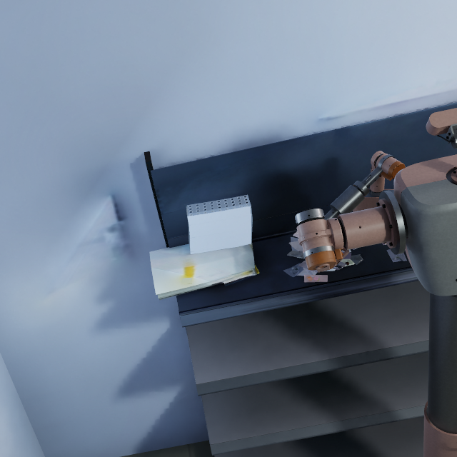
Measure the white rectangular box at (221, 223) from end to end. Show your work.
Actual size ≈ 22.1 cm
Edge pixels: (188, 229), (252, 219)
Apparent size = √((252 - 188)² + (229 - 219)²) = 65 px
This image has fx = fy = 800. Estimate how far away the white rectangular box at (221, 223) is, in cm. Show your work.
Depth = focal length × actual size / apparent size = 800 × 22.1 / 65 = 272.0 cm
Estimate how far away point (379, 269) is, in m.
2.609
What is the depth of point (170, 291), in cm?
271.9
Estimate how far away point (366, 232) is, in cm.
202.0
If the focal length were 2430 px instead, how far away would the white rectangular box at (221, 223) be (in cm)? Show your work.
Depth = focal length × actual size / apparent size = 2430 × 22.1 / 65 = 826.2 cm
